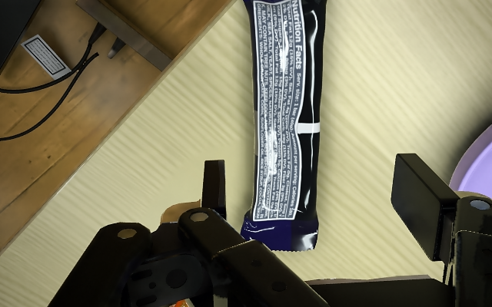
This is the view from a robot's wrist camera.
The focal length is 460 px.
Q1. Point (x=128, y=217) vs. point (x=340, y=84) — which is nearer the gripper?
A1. Point (x=340, y=84)

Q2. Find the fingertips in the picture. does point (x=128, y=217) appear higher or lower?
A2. Lower

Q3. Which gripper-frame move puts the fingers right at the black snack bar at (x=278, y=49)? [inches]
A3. Left: 0.1 inches; up: 1.3 inches; forward: 3.1 inches

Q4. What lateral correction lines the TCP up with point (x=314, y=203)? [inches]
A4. Right: 0.8 inches

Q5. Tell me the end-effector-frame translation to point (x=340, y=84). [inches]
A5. Right: 1.4 inches; up: 0.4 inches; forward: 3.8 inches

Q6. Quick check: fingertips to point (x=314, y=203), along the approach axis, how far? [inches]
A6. 3.0 inches

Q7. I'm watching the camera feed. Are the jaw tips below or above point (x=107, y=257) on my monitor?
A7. Above

